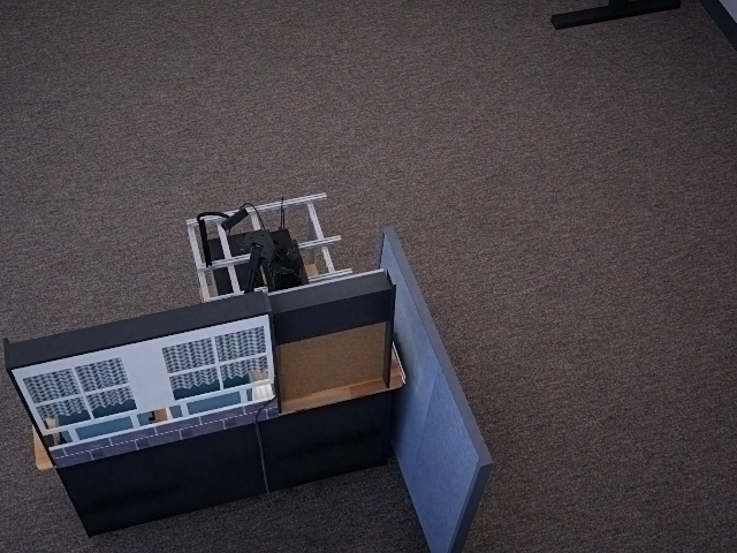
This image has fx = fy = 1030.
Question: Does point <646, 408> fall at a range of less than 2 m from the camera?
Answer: No

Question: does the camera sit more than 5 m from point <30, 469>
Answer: No

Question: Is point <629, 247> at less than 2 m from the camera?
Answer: No

